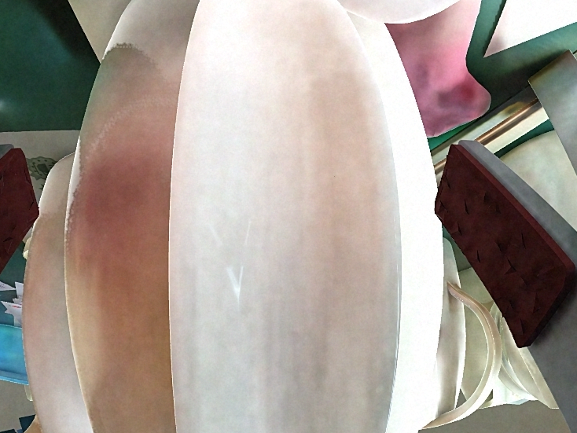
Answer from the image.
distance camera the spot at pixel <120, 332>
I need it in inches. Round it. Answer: 3
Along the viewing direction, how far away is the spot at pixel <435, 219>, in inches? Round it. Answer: 5
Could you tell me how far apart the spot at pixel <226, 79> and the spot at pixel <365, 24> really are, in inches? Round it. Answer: 4
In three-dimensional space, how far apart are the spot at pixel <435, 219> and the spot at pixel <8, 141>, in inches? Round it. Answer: 11
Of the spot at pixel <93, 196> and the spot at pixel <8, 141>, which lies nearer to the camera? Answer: spot at pixel <93, 196>
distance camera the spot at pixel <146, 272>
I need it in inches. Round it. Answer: 3
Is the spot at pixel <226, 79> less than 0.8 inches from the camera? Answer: no
